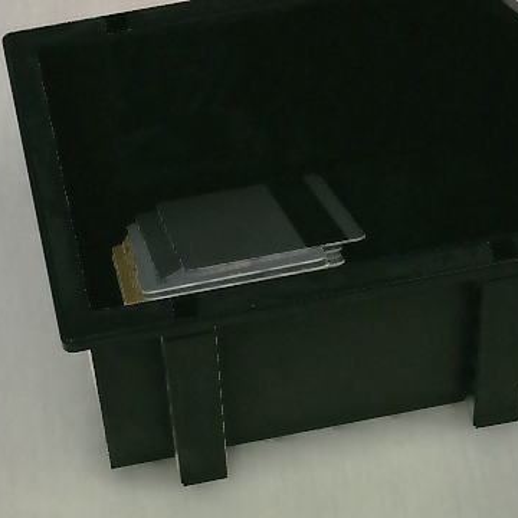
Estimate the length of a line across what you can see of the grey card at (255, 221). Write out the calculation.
Actual span ≈ 5.4 cm
Edges: (169, 238), (343, 205)
Span in pixels = √((343 − 169)² + (238 − 205)²) = 177 px
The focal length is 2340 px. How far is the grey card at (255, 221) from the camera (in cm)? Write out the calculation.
Distance from the camera = focal length × actual span ÷ span in pixels = 2340 × 5.4 ÷ 177 = 71.4 cm
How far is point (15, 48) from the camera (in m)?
0.698
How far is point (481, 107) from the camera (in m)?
0.757
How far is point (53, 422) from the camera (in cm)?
71.0
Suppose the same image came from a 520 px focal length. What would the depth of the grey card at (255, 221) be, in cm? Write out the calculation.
Distance from the camera = focal length × actual span ÷ span in pixels = 520 × 5.4 ÷ 177 = 15.9 cm
